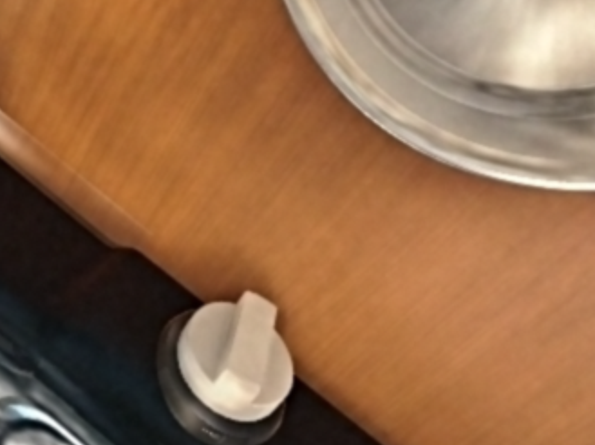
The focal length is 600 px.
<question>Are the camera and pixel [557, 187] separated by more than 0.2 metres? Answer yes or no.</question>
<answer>No.</answer>
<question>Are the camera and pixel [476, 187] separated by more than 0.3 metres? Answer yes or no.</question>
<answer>No.</answer>
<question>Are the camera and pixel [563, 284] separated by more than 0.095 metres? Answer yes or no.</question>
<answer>Yes.</answer>
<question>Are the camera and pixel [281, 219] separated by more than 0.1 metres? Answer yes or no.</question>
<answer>Yes.</answer>
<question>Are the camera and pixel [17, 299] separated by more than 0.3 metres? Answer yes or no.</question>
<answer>No.</answer>
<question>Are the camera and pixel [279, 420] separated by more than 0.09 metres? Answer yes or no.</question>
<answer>Yes.</answer>
